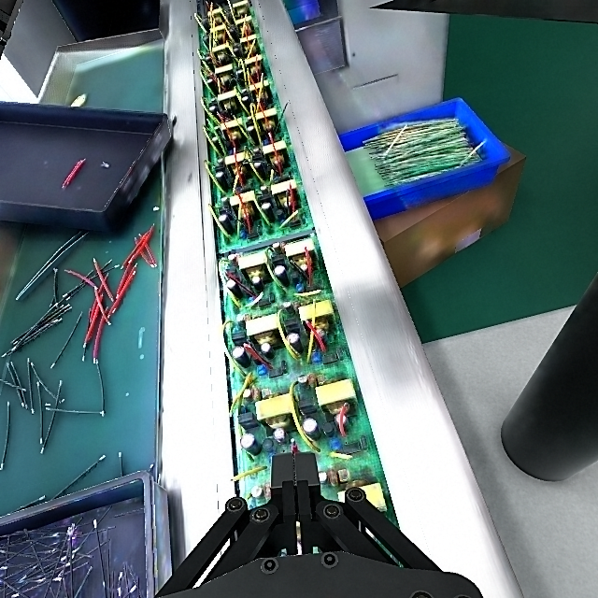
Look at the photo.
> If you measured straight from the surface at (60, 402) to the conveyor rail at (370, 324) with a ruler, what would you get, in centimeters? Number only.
24.0
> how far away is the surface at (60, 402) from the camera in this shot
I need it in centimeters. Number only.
31.4
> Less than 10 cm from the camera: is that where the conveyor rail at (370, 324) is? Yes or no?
No.
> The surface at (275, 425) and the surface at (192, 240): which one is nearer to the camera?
surface at (275, 425)
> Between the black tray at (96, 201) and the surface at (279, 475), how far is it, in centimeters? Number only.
37.6
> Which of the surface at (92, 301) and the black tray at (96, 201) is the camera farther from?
black tray at (96, 201)
